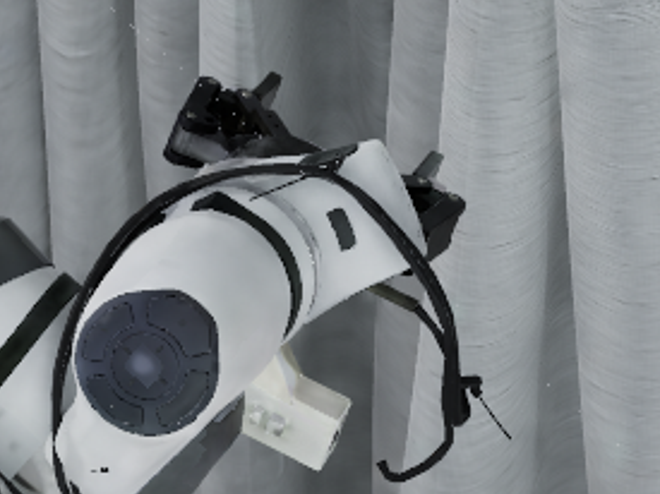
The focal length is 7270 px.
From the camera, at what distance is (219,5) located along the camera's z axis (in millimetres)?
4080

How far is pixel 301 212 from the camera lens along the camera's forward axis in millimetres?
3510

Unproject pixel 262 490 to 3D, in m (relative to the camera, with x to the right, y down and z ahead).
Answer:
(-0.043, 0.156, 4.666)

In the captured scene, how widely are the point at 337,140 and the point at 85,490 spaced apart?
1063 millimetres

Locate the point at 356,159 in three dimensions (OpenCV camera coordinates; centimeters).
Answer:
(1.3, -4.2, 350.4)

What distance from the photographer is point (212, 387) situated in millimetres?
3402

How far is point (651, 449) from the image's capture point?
4.155 metres

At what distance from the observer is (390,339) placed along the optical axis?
446.5 centimetres

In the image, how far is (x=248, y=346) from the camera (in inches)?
134.57

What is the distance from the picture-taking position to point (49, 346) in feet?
11.374

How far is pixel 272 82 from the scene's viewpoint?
370.0 cm

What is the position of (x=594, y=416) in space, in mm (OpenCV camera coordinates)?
(151, 97, 4150)

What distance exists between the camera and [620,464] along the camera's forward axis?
164.90 inches
